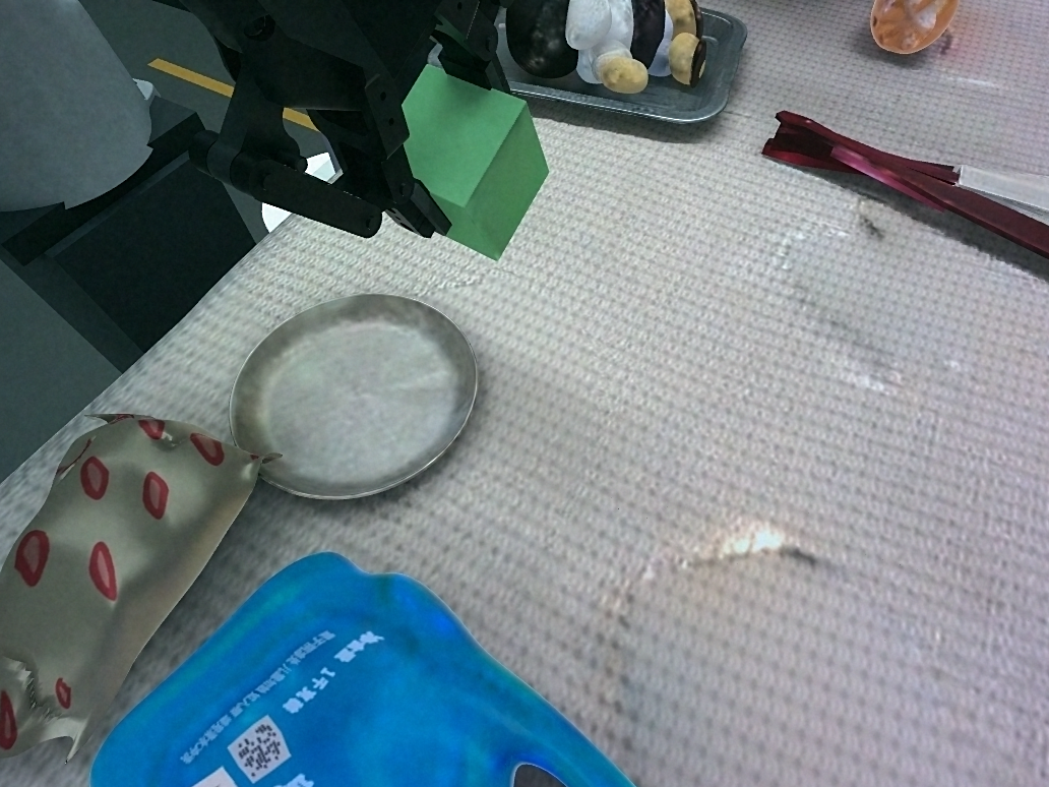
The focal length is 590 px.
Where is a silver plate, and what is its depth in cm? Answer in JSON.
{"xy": [383, 364], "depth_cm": 36.1}
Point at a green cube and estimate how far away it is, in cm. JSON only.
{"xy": [498, 167], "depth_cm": 23.8}
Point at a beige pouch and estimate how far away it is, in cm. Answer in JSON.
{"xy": [149, 544], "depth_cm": 25.1}
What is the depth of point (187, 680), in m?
0.206
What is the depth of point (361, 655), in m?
0.211
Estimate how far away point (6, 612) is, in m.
0.232
